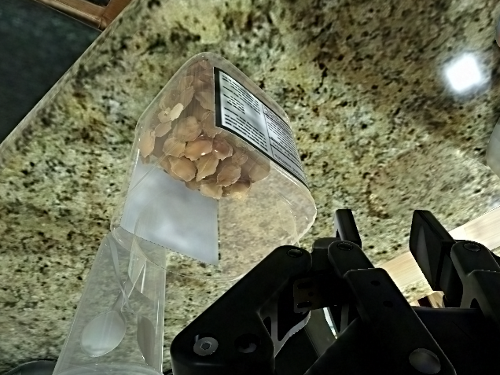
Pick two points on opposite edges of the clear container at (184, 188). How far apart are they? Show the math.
Real size ≈ 16.6 cm
Edges: (114, 239), (290, 122)
Apparent size = sqrt((290 - 114)^2 + (239 - 122)^2) = 211 px
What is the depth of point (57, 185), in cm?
35.4
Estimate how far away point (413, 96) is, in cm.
34.5
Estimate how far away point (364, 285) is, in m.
0.09
